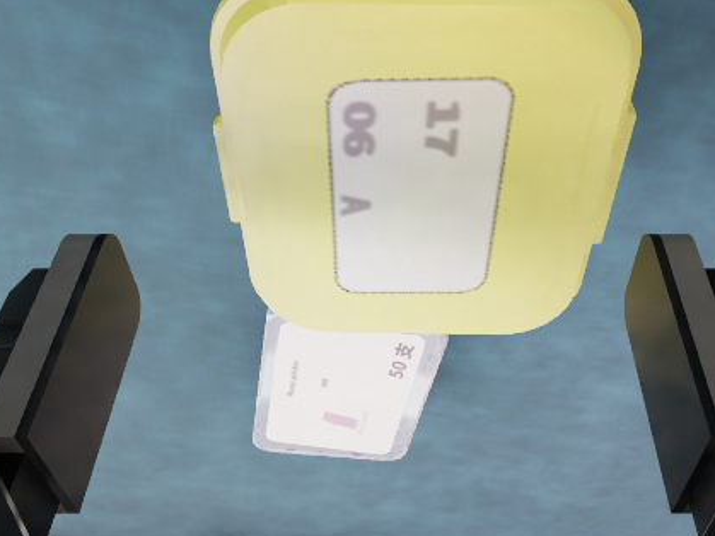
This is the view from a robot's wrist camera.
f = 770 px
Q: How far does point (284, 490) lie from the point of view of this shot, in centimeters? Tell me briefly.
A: Its depth is about 39.3 cm.
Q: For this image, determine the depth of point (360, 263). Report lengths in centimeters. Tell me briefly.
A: I'd say 16.6 cm.
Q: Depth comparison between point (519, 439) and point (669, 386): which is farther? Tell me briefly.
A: Point (519, 439).
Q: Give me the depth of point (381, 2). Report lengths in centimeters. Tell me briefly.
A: Roughly 12.0 cm from the viewpoint.
